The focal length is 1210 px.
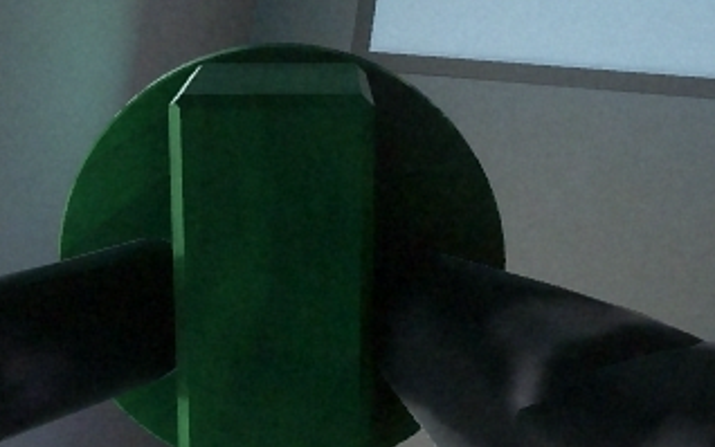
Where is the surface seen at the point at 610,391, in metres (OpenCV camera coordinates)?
(0.016, 0.011, 0.078)

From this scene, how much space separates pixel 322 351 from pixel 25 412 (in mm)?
24

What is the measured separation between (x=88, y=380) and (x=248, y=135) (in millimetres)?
23

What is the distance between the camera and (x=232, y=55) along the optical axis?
0.360 feet

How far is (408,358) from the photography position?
96 millimetres

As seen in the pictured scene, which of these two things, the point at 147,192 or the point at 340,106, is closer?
the point at 340,106

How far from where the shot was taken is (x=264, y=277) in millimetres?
96

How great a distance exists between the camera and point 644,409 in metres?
0.07

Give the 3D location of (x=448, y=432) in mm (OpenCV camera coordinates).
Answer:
(7, 15, 90)

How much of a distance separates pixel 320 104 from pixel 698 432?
0.122 ft

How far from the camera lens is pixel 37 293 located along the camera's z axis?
0.09m

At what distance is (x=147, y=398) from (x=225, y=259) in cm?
2.9

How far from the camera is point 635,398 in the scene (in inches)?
3.00

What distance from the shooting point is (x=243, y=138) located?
9.3 cm

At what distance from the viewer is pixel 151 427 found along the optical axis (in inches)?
4.69

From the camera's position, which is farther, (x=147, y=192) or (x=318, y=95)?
(x=147, y=192)

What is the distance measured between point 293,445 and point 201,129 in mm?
27

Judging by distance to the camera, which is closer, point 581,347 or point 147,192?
point 581,347

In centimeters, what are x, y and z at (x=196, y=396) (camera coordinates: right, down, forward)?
(-1.3, 1.4, 9.8)

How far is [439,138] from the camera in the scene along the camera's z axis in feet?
0.37

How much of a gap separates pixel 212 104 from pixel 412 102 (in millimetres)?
25
